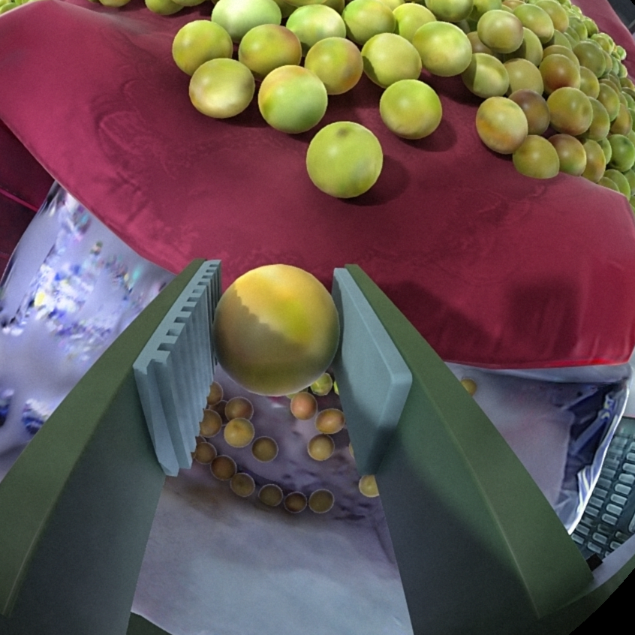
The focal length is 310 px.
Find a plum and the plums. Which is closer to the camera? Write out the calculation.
Plum: pixel (283, 304), depth ≈ 6.0 cm
Plums: pixel (241, 484), depth ≈ 32.8 cm
Depths: 6.0 < 32.8
Answer: plum
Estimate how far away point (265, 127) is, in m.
0.141
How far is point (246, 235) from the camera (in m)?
0.125
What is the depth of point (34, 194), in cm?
39.6
